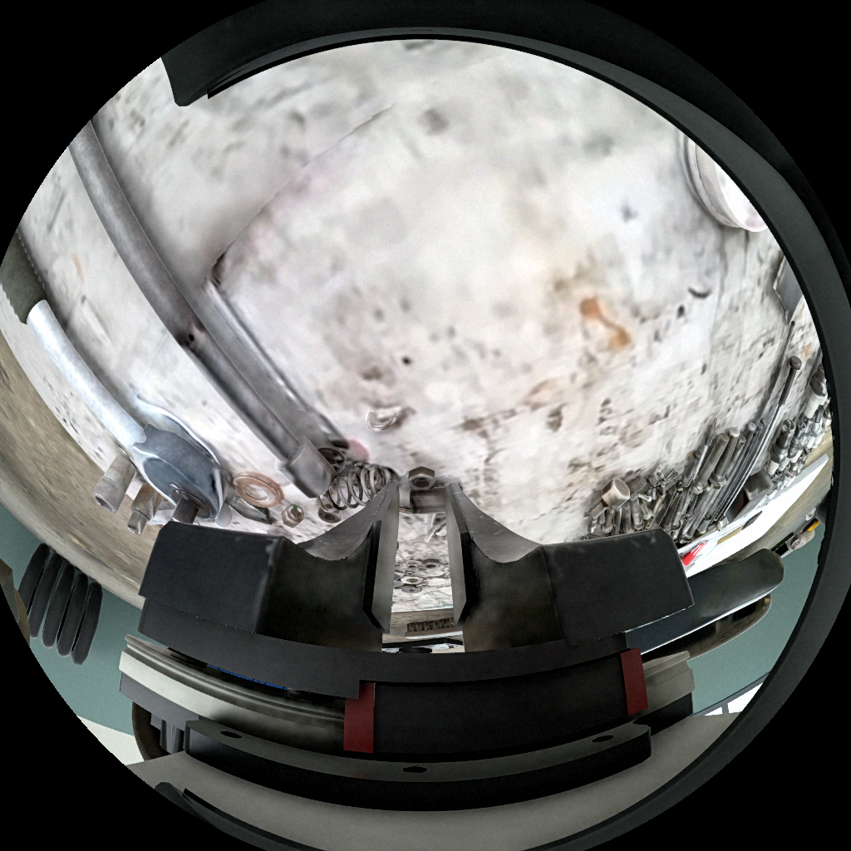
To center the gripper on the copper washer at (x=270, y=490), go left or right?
left
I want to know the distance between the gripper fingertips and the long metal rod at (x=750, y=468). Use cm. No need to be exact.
28
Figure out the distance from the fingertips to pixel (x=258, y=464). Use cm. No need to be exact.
9
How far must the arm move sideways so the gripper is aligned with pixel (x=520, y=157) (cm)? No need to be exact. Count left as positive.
-3
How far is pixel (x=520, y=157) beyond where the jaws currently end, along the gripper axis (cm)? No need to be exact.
2
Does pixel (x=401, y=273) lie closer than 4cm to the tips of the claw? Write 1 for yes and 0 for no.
0
